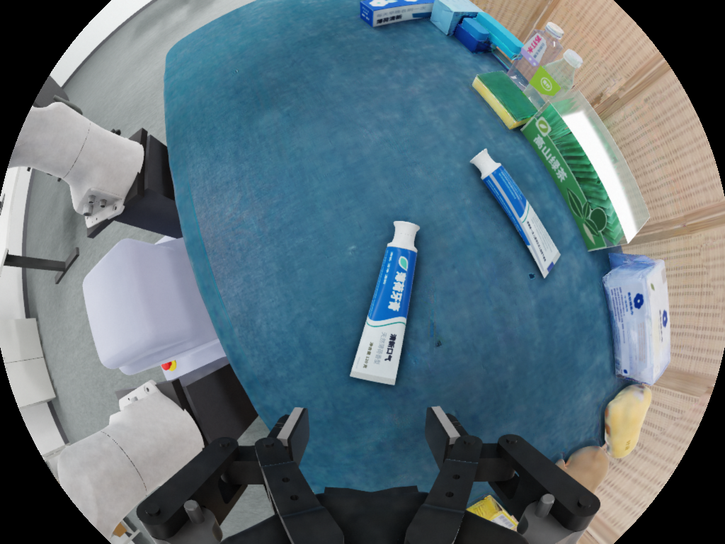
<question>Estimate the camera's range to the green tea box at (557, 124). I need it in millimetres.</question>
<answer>Around 253 millimetres.</answer>
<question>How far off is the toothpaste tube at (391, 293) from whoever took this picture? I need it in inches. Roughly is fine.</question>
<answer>About 11 inches from the camera.</answer>
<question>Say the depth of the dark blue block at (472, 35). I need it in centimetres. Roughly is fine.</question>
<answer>Around 31 centimetres.</answer>
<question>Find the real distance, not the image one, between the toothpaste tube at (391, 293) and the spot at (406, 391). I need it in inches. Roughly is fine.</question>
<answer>Somewhere around 5 inches.</answer>
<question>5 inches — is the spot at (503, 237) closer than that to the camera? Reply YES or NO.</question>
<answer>NO</answer>
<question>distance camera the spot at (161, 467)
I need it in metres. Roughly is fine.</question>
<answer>0.19 metres.</answer>
